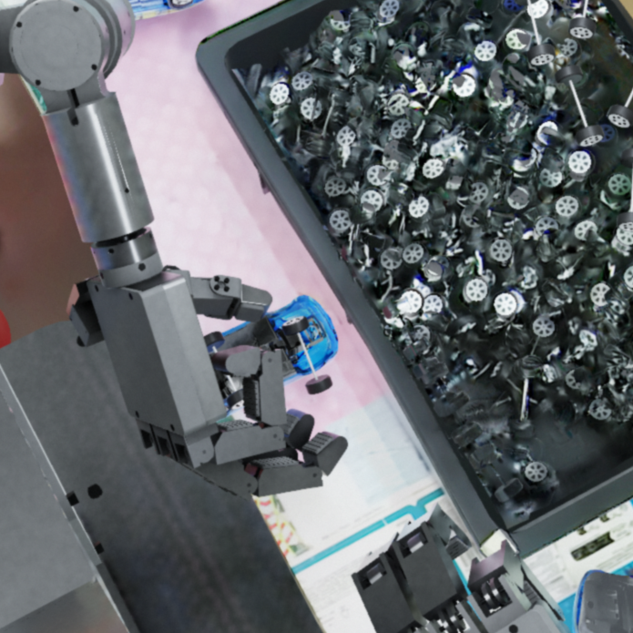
In this image, the depth of the point at (423, 181) is roughly 1.37m.
The distance between the lens and the black wheel axle located at (292, 327) is 1.38m.
From the viewpoint, the point at (159, 269) is farther than the point at (42, 505) by approximately 0.45m.
